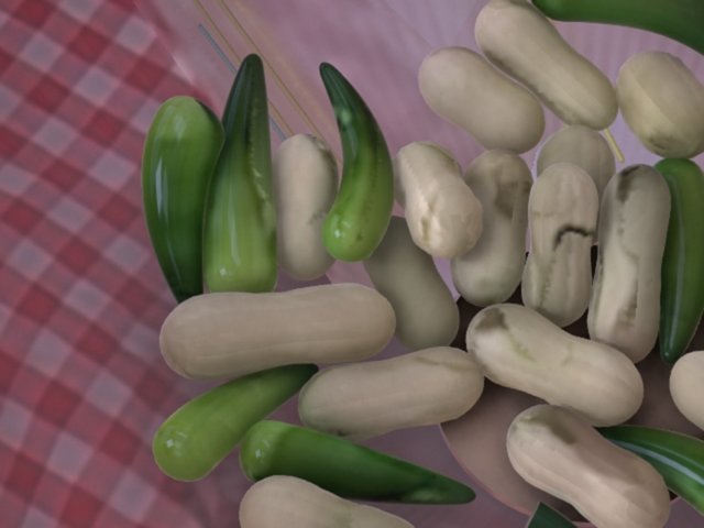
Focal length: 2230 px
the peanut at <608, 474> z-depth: 41.7 cm
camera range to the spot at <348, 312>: 42.6 cm
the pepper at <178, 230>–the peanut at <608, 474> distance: 9.4 cm
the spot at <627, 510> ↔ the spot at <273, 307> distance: 7.7 cm
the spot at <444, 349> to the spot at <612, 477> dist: 4.1 cm
